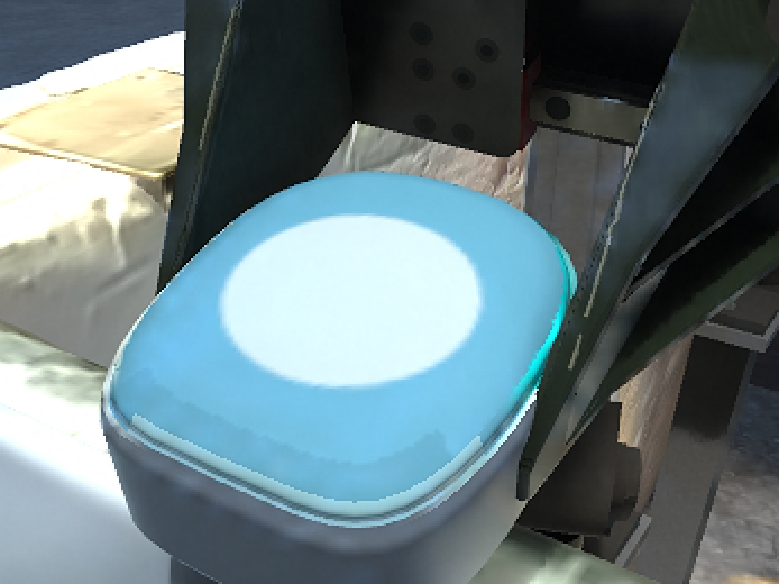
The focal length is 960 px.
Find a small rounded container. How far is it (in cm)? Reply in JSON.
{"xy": [281, 463], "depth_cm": 14.0}
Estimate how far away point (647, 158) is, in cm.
14.0
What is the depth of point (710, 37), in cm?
13.5
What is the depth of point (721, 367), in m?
0.930
